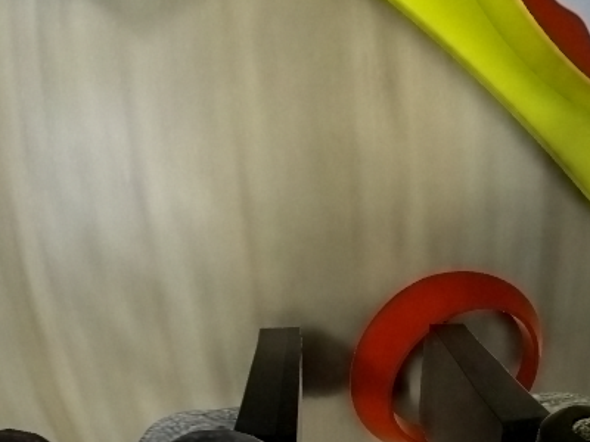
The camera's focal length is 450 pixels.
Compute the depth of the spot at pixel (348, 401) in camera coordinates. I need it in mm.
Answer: The depth is 89 millimetres.
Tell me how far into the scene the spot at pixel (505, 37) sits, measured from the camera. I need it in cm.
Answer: Depth: 6.5 centimetres.
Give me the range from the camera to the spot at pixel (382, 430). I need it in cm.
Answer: Around 8.4 centimetres.
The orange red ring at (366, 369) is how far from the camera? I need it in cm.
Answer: Around 8.2 centimetres.
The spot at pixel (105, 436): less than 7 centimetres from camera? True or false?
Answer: false
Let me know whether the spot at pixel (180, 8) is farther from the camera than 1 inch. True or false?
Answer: true
